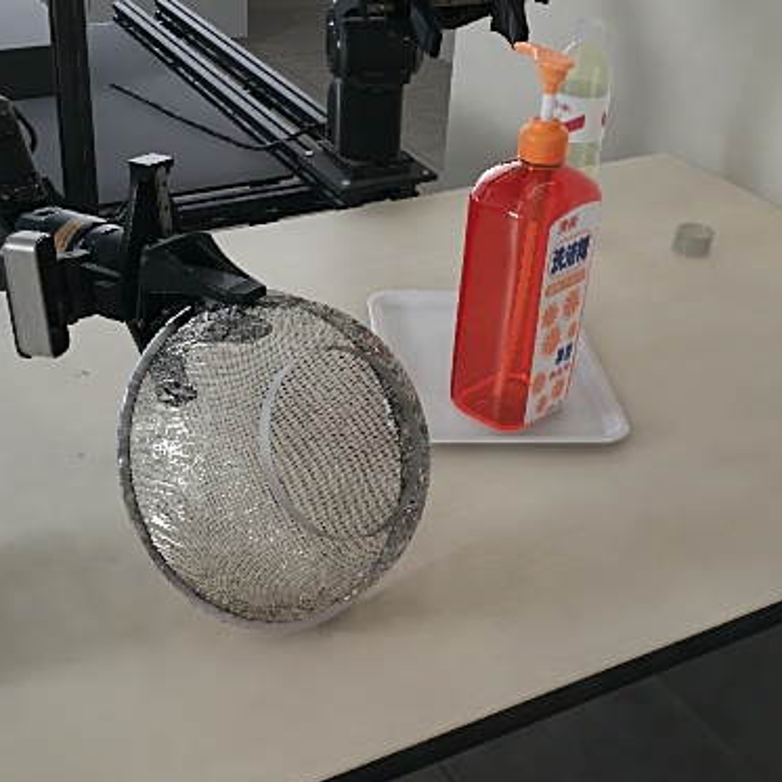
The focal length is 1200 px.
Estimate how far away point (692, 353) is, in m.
1.084
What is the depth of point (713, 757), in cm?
167.1
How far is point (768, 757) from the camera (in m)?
1.619
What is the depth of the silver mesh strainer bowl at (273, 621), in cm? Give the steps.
Physical size ≈ 20.0 cm
Opposite edges: (152, 339), (385, 573)
Size in pixels = √((385 − 152)² + (573 − 339)²) = 330 px
Depth = focal length × physical size ÷ size in pixels = 1200 × 20.0 ÷ 330 = 72.7 cm
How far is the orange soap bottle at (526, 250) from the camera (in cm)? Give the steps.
Physical size ≈ 28.9 cm
Opposite edges: (496, 429), (560, 52)
Size in pixels = √((560 − 496)² + (429 − 52)²) = 382 px
Depth = focal length × physical size ÷ size in pixels = 1200 × 28.9 ÷ 382 = 90.8 cm
